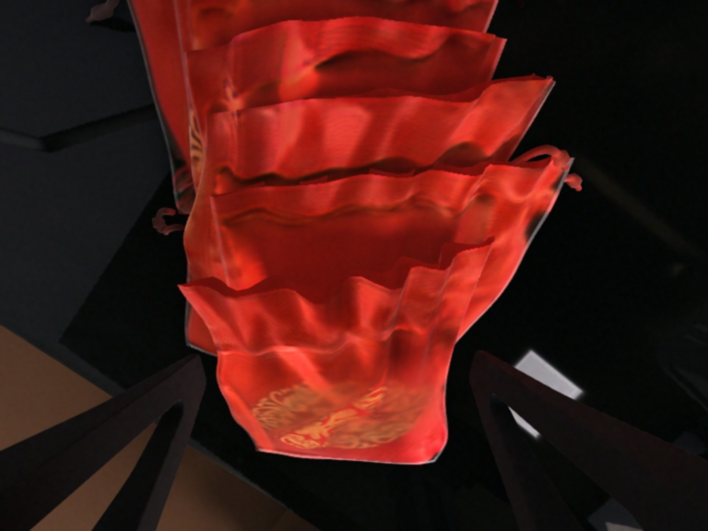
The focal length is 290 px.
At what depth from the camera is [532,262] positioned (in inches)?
5.70

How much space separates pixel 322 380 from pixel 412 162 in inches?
3.35

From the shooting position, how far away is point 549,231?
142 millimetres

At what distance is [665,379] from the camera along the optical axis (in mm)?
150

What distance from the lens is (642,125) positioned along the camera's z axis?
0.134 m

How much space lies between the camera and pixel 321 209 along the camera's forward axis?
85 mm

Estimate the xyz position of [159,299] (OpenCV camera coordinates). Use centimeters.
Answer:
(-10.4, 1.8, 15.6)

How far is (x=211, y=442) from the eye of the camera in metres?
0.167

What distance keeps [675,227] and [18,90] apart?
32.5 cm

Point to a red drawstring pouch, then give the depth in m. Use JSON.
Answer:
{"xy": [302, 386], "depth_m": 0.116}

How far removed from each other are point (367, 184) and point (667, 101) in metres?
0.156

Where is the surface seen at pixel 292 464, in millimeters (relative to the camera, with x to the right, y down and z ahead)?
(-35, 113, 166)

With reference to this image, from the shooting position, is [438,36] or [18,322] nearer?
[438,36]

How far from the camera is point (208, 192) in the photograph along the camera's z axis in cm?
9.3

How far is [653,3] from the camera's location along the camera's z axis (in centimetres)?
12.7

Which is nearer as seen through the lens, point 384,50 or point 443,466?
point 384,50

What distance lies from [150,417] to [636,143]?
0.215 metres

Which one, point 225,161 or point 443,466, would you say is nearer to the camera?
point 225,161
